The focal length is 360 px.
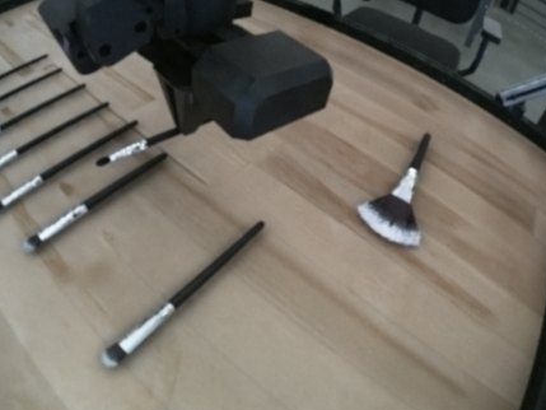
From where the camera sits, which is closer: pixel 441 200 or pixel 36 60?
pixel 441 200

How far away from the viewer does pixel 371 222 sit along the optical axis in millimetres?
274

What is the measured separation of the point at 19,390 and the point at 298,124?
31.4cm

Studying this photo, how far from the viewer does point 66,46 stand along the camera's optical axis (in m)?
0.127

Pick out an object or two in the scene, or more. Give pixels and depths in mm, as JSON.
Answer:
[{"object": "black makeup brush", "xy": [140, 331], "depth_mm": 189}, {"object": "fan makeup brush", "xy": [396, 223], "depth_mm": 272}]

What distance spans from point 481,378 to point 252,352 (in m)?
0.163

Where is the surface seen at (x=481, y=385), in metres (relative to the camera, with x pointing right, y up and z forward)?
(0.147, -0.127, 0.203)

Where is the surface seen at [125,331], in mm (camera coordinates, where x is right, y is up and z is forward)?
(-86, -77, 194)

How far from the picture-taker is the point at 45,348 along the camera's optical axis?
6.84 inches

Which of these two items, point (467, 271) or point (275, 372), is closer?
point (275, 372)

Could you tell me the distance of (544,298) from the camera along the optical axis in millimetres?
255

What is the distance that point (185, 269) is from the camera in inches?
8.96

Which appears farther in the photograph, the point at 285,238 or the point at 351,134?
the point at 351,134

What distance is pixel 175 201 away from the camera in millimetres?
260

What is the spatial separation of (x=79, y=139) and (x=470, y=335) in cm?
35.5

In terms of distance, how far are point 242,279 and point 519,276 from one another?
0.242 meters

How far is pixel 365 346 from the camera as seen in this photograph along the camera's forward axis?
0.214 metres

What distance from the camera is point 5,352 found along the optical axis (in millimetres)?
164
